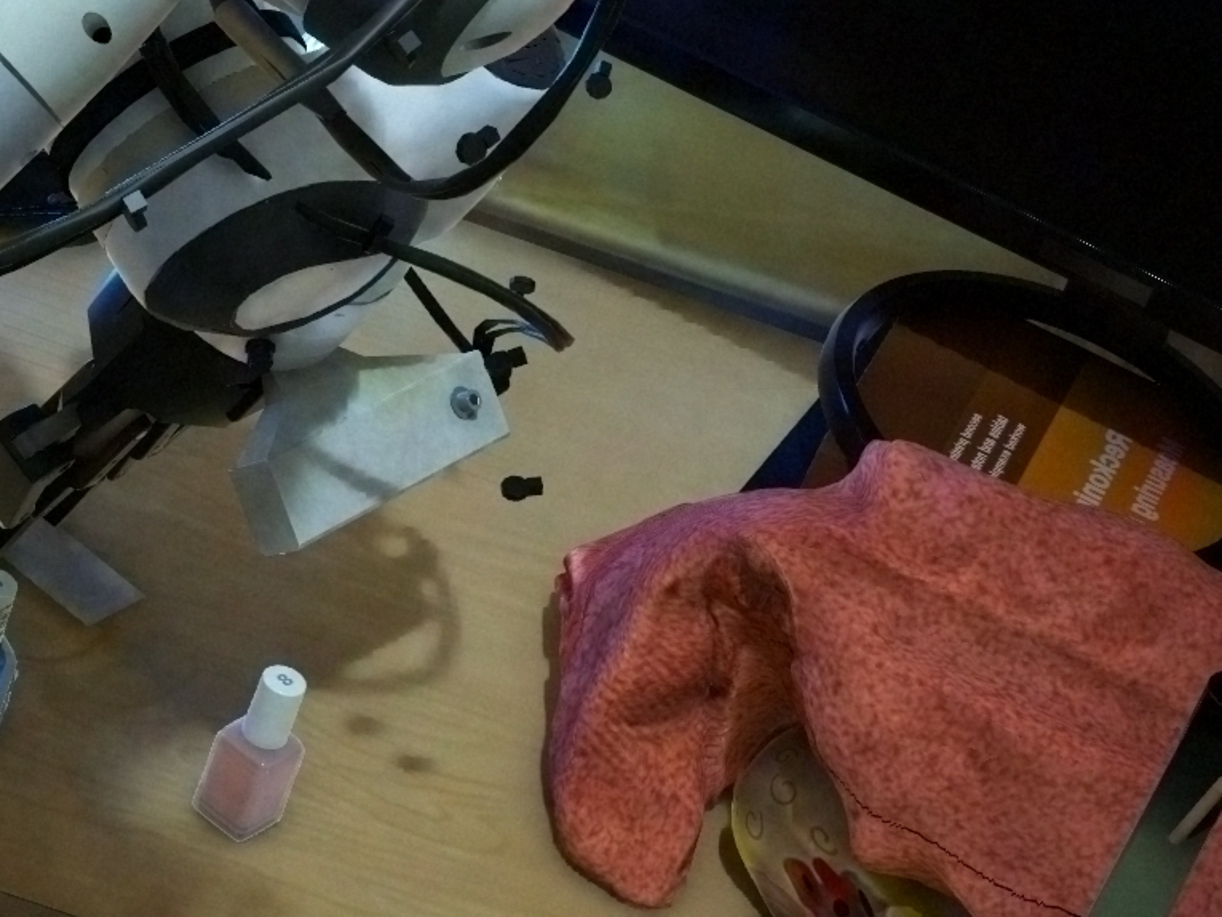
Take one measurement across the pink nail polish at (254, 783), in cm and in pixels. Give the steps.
True size: about 3.5 cm
Opposite edges: (206, 766), (288, 796)
Apparent size = sqrt((288 - 206)^2 + (796 - 766)^2) = 87 px
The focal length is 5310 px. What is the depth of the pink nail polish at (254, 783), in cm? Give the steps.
Distance = focal length * true size / apparent size = 5310 * 3.5 / 87 = 213.6 cm
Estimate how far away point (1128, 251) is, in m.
2.190
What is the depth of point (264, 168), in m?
1.817
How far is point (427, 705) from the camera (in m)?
2.114
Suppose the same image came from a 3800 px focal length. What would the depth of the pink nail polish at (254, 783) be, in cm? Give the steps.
Distance = focal length * true size / apparent size = 3800 * 3.5 / 87 = 152.9 cm
